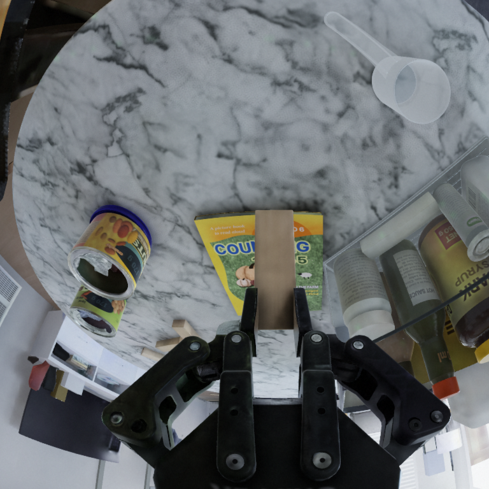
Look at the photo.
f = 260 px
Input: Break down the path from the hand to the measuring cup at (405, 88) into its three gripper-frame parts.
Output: Right 10.9 cm, then up 14.1 cm, then forward 8.3 cm.
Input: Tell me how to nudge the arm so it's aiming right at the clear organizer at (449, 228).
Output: Right 15.1 cm, then up 3.0 cm.
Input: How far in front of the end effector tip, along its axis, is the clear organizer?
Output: 4.8 cm.
